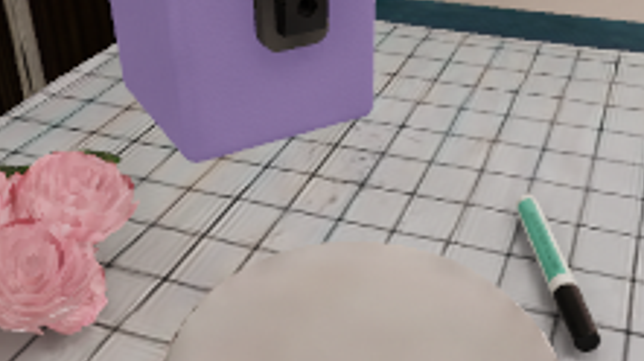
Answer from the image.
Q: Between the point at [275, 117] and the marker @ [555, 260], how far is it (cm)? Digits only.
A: 26.5
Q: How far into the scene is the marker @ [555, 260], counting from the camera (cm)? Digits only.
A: 46.5
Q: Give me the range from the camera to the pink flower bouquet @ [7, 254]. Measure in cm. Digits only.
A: 40.3
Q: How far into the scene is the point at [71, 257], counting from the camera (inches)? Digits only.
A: 16.1
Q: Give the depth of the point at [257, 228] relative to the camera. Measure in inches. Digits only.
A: 20.9
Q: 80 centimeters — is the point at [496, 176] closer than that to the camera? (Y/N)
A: Y
